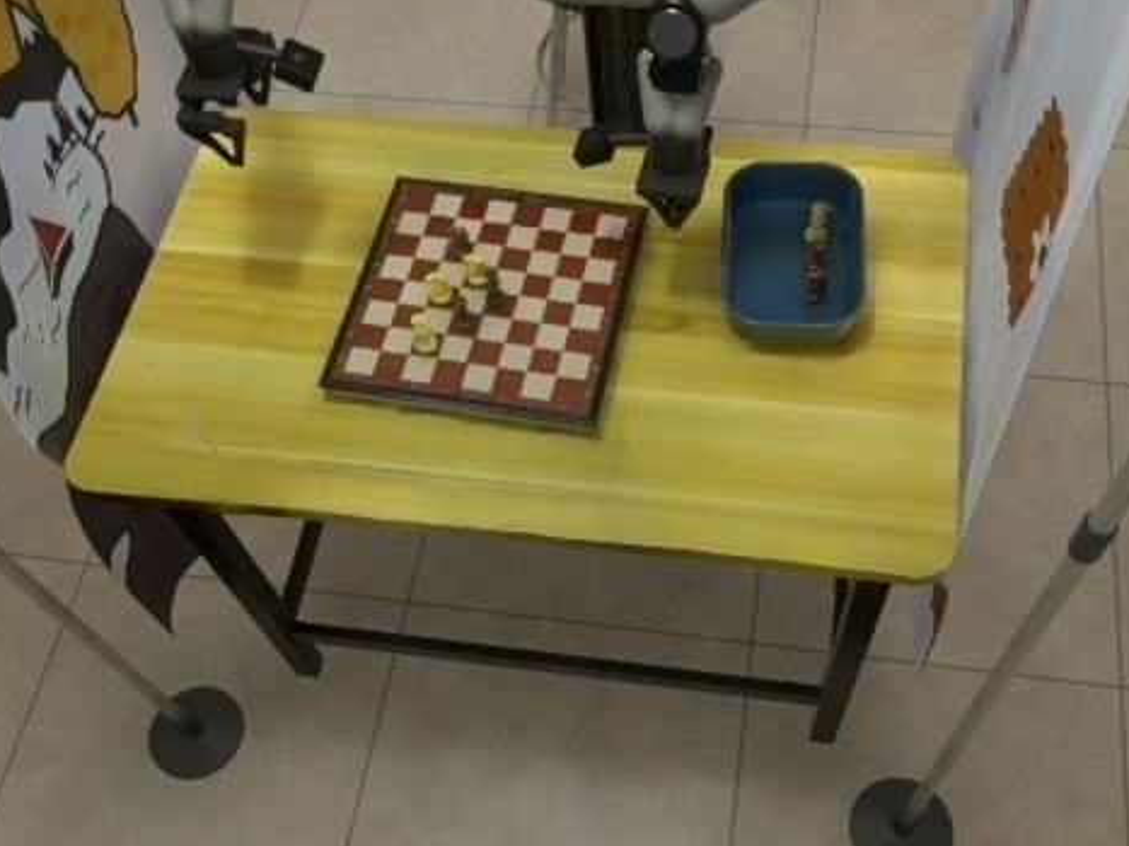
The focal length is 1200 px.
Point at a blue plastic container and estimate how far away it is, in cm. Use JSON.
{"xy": [748, 274], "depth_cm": 145.5}
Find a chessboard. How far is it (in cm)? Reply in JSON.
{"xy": [564, 308], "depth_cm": 141.9}
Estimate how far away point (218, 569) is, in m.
1.672
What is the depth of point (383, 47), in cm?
277.0
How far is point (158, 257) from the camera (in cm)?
152.6
